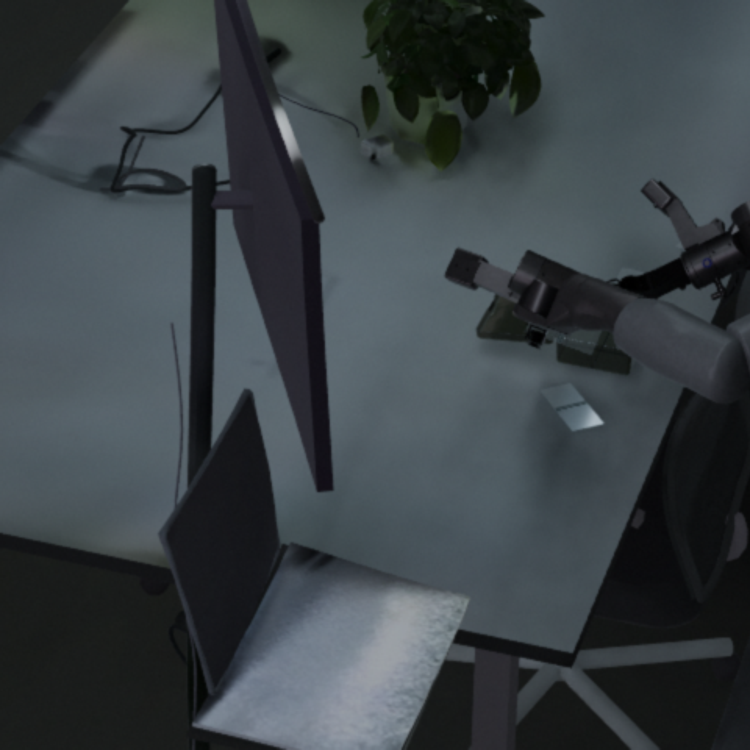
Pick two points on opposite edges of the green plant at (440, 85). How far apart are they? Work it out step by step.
Real size ≈ 25.7 cm
Opposite edges: (386, 85), (540, 85)
Size in the image = 540 - 386 = 154 px
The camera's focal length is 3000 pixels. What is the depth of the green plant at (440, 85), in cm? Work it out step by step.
Distance = focal length · real size / size in the image = 3000 · 25.7 / 154 = 500.6 cm
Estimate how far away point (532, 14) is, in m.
4.782
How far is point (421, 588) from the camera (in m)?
3.764
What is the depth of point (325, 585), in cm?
375.0
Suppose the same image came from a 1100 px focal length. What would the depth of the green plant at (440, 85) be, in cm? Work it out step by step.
Distance = focal length · real size / size in the image = 1100 · 25.7 / 154 = 183.6 cm
